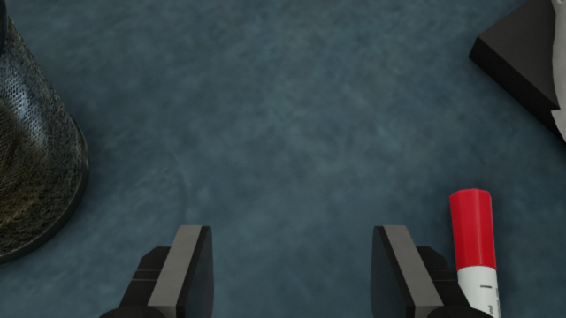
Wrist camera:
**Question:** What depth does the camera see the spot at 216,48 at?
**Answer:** roughly 30.7 cm

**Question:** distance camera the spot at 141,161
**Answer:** roughly 28.0 cm

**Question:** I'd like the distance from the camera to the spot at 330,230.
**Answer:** roughly 26.5 cm

